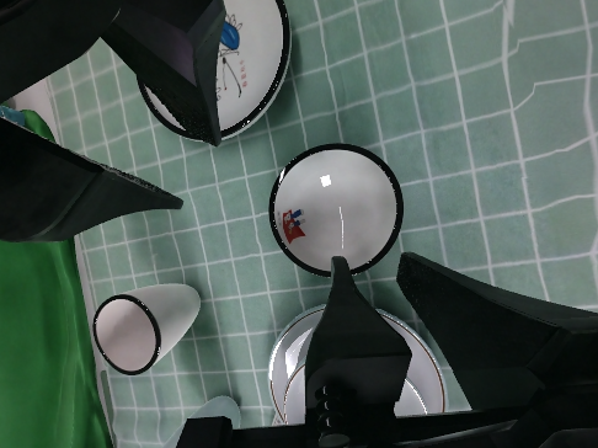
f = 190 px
how far away is the white cup @ (127, 337) from the camera in this shot
A rough figure will do.
The camera is 21 cm from the white cup @ (127, 337).
Which one is more in the foreground, point (441, 323) or the white bowl @ (322, 180)?
I'd say point (441, 323).
From the white bowl @ (322, 180), how far is the white cup @ (127, 337)? A rough figure will do.
I get 27 cm.
From the camera, how far is point (575, 287)? A rough figure will do.
Depth: 16 cm.
